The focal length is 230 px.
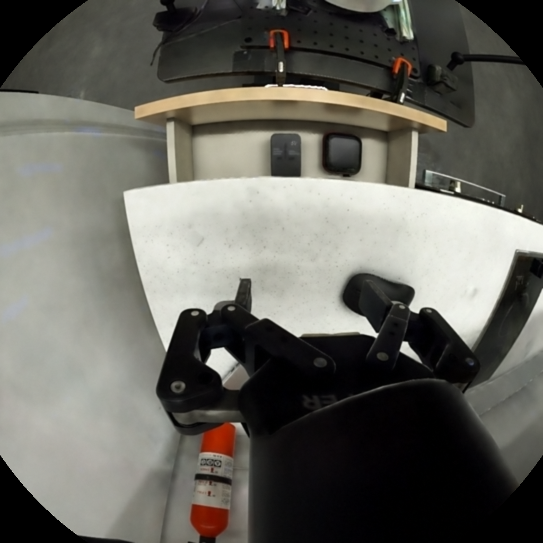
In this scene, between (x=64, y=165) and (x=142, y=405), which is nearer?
(x=64, y=165)

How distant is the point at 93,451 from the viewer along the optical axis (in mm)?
171

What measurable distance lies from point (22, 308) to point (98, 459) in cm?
23.9

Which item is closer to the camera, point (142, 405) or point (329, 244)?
point (329, 244)

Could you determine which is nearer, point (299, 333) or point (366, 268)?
point (366, 268)

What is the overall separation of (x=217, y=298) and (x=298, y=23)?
0.448 m

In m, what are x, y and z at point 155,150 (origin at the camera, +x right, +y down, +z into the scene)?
(-0.261, -0.273, 0.412)

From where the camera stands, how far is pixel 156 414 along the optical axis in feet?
1.229

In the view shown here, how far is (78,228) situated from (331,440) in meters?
0.339

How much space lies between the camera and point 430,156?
0.940m

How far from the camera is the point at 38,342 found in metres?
0.142

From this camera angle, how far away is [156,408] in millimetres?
381

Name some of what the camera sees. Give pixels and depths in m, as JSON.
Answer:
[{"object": "red fire extinguisher", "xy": [219, 469], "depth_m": 0.349}, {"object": "black box", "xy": [286, 151], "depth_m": 0.321}]

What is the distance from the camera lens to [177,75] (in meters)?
0.241

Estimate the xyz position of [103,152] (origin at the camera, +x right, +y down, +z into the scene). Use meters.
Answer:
(-0.259, -0.183, 0.247)

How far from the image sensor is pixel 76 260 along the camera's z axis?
219 millimetres

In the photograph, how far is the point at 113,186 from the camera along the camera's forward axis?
28.9cm

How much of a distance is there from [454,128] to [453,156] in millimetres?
184
